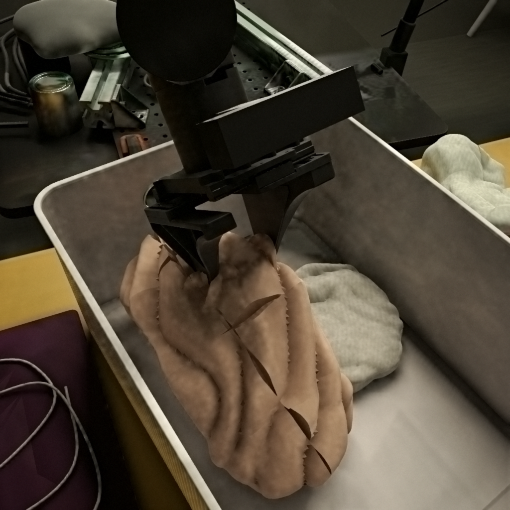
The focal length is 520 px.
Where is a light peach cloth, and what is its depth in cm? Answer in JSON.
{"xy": [238, 357], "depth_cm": 38.6}
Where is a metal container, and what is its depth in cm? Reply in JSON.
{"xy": [63, 101], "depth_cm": 65.7}
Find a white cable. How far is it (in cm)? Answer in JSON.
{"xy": [53, 388], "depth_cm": 45.3}
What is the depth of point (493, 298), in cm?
43.0
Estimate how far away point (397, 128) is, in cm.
73.6
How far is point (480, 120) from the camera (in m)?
2.107
